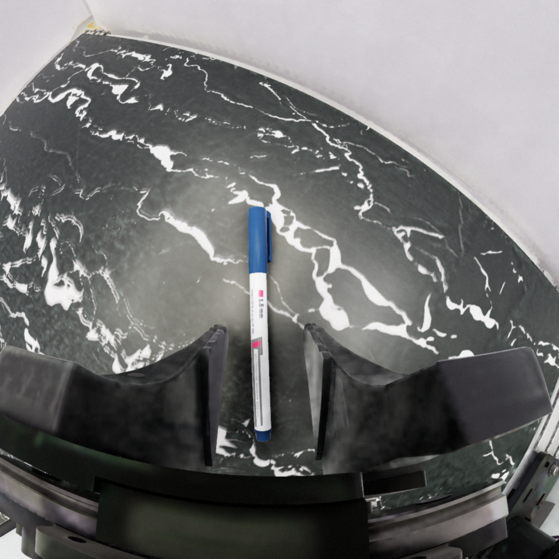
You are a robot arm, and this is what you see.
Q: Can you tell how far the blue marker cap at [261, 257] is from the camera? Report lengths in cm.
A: 16.0
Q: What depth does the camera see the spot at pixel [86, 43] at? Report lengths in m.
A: 0.208
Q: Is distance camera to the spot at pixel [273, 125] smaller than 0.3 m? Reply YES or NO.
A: YES
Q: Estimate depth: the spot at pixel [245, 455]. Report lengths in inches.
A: 6.0
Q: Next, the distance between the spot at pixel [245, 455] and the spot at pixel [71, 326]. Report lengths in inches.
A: 5.8
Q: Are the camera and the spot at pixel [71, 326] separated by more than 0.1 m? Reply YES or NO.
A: YES
